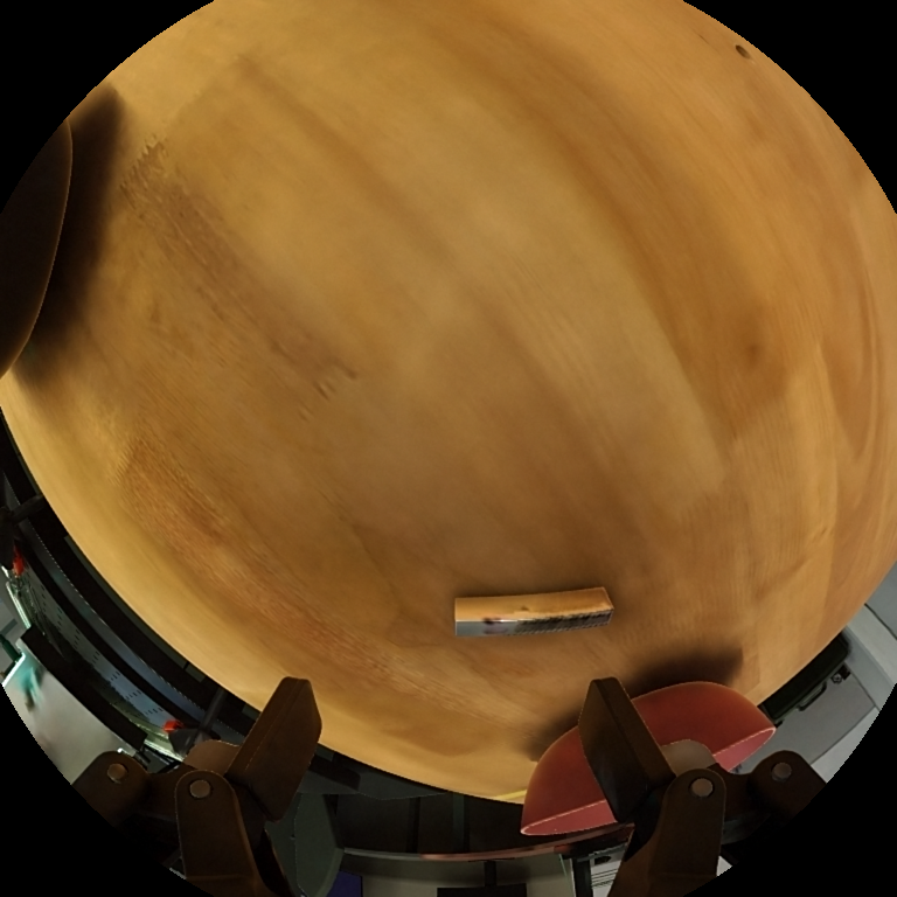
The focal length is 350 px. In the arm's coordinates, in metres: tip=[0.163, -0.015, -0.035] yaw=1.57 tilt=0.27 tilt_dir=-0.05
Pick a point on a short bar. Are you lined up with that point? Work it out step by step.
Short bar: pixel (506, 620)
Where the gripper would land: (451, 597)
Gap right in the picture ≈ 0.019 m
Gap up in the picture ≈ 0.001 m
Picture right, in the arm's axes = (cos(yaw), sin(yaw)) = (cos(1.57), sin(1.57)) = (0.001, 1.000)
Picture up, in the arm's axes = (-sin(yaw), cos(yaw)) = (-1.000, 0.001)
Move = gap right * picture right + gap up * picture up = 0.019 * (0.001, 1.000) + 0.001 * (-1.000, 0.001) = (-0.001, 0.019) m
New position = tip + move = (0.163, -0.015) + (-0.001, 0.019) = (0.162, 0.004) m
Length of the move = sqrt((-0.001)^2 + 0.019^2) = 0.019 m
Lined up (within 0.02 m)? 0.019 < 0.02, so yes
